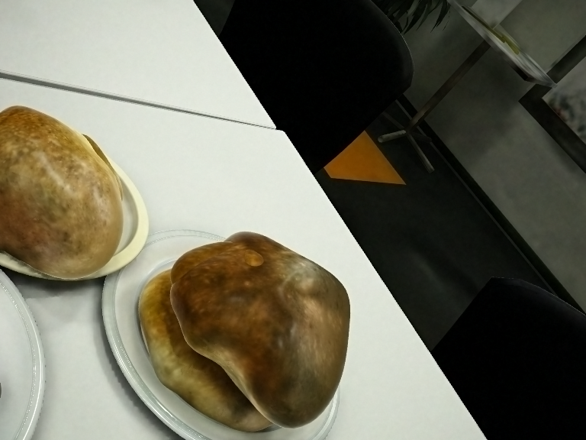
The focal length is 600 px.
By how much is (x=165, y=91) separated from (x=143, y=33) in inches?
3.99

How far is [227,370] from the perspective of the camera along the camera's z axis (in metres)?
0.356

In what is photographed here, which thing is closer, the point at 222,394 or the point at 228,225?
the point at 222,394

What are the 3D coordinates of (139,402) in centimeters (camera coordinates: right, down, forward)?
(-9.0, 10.7, 35.3)

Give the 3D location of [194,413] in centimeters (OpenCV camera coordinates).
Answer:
(-5.9, 11.6, 36.1)

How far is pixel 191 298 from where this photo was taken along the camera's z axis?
34.5 centimetres

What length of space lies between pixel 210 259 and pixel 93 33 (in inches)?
13.78

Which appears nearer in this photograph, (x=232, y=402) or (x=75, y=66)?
(x=232, y=402)

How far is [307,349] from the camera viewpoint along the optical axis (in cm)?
34.5

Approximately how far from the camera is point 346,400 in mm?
464

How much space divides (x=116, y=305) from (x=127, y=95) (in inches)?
10.23

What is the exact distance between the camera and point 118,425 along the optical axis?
0.335m

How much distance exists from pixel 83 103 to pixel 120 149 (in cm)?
5.5

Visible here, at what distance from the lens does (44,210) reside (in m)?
0.333

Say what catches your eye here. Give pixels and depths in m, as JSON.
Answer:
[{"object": "brown pastries", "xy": [239, 325], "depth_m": 0.337}]

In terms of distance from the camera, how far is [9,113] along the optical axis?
0.347m

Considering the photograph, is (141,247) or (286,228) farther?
(286,228)

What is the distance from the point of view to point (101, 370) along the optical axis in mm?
353
